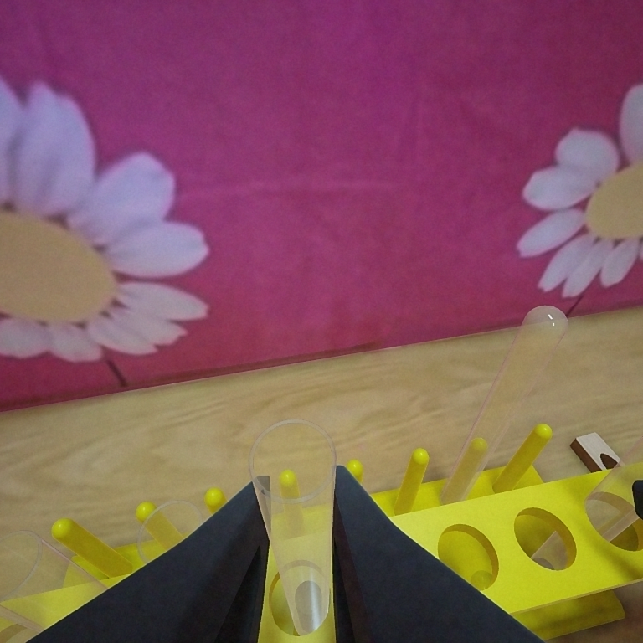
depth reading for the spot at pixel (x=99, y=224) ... 18.4 cm
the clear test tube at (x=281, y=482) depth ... 8.4 cm
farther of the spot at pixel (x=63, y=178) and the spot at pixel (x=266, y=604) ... the spot at pixel (x=63, y=178)
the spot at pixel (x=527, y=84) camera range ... 20.9 cm
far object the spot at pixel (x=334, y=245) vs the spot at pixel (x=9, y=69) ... the spot at pixel (x=334, y=245)
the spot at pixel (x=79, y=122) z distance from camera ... 15.9 cm
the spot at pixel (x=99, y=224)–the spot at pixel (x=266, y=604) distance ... 18.2 cm
